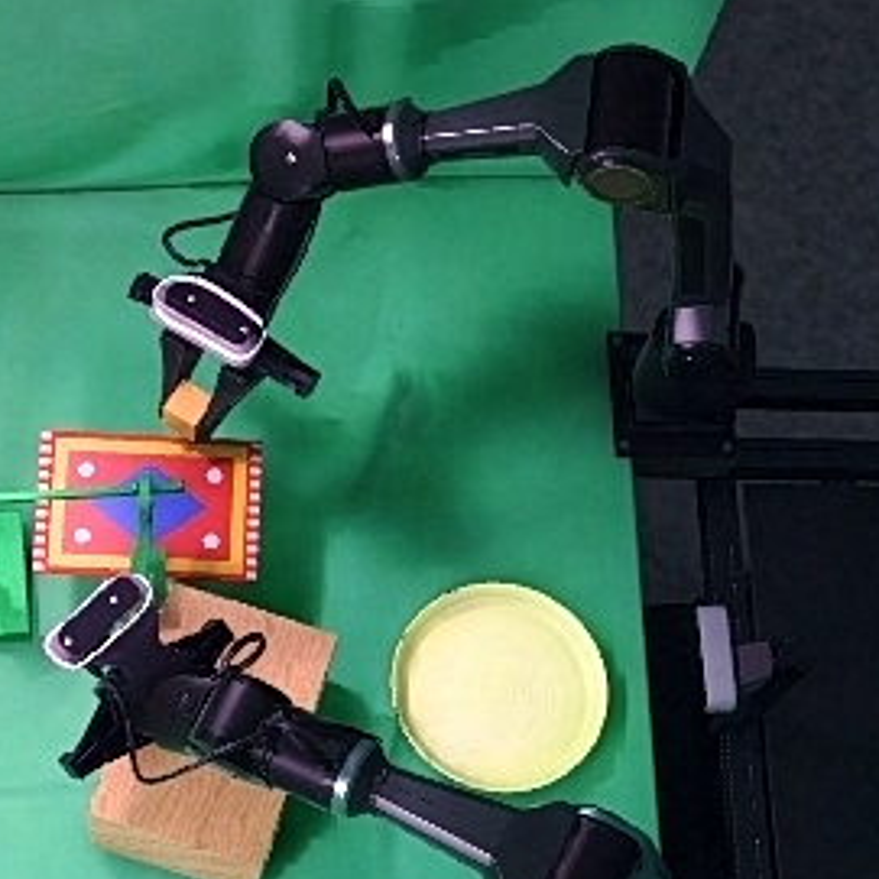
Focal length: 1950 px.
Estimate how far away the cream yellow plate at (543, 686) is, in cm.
167.5
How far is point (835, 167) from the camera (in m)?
2.750
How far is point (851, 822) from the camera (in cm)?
173.7
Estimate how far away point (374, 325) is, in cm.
175.7
